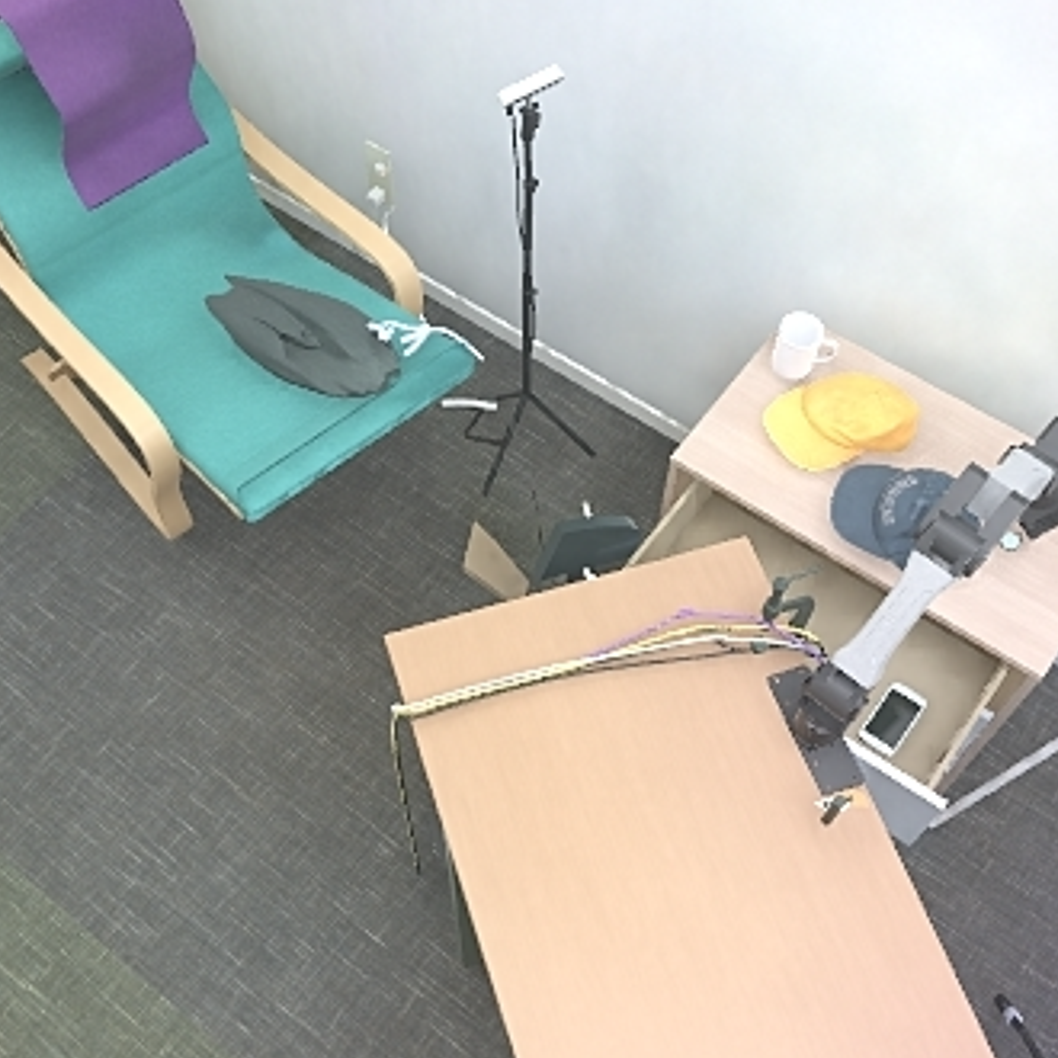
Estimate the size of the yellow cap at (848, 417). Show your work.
True size ≈ 23.8 cm
Edge pixels: (773, 436), (913, 402)
Size in pixels = √((913 - 773)² + (436 - 402)²) = 144 px
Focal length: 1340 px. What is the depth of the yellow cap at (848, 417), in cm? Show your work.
Distance from the camera = focal length · true size / size in pixels = 1340 · 23.8 / 144 = 221.5 cm
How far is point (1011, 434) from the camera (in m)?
2.32
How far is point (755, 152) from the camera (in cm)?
233.9
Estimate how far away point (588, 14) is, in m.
2.35
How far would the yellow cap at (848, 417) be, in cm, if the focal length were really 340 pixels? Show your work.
Distance from the camera = focal length · true size / size in pixels = 340 · 23.8 / 144 = 56.2 cm
